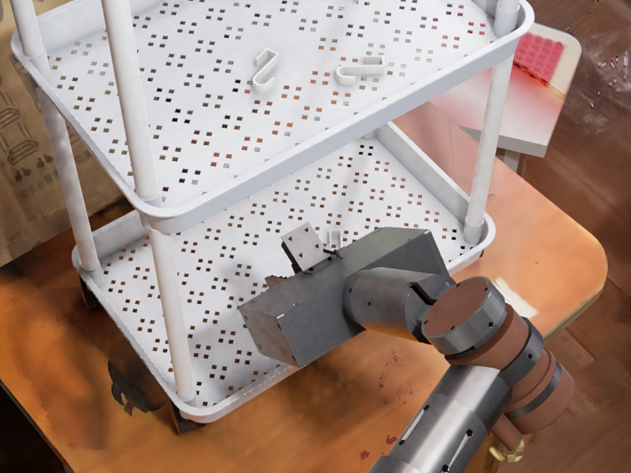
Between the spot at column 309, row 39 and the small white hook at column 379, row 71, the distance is 0.071 m.
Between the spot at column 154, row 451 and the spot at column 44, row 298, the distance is 0.214 m.
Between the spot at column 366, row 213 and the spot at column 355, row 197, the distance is 0.024 m.
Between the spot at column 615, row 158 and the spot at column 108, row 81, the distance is 1.396 m.
